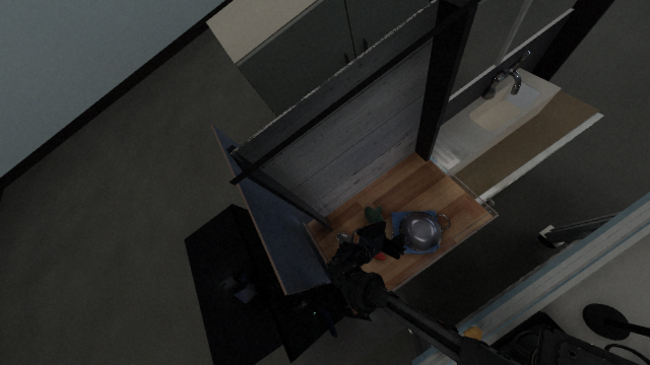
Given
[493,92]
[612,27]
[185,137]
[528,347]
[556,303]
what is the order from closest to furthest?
[528,347]
[556,303]
[493,92]
[612,27]
[185,137]

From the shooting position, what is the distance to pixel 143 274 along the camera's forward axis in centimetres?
141.8

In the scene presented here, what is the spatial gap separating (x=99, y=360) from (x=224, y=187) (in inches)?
49.81

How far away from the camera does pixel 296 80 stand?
870 millimetres

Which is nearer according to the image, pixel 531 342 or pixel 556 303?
pixel 531 342

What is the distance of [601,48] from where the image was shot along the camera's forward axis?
105.5 cm

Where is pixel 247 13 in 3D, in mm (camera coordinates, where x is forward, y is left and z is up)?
(823, 303, 660)

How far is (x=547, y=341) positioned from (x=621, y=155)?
1.316 meters

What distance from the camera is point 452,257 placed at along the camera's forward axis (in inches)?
36.57

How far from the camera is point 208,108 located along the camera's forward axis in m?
1.869

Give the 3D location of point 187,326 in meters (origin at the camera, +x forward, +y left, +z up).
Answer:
(1.187, 0.776, -0.816)

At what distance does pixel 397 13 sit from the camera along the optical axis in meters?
0.889

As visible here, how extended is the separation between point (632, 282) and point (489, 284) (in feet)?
1.596

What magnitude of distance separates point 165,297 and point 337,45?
1.701 m

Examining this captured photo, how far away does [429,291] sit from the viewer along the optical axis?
91.0 cm

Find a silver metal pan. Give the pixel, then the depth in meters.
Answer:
[410, 225], 0.507 meters

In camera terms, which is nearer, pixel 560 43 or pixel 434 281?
pixel 560 43

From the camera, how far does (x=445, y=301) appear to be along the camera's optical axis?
0.880 m
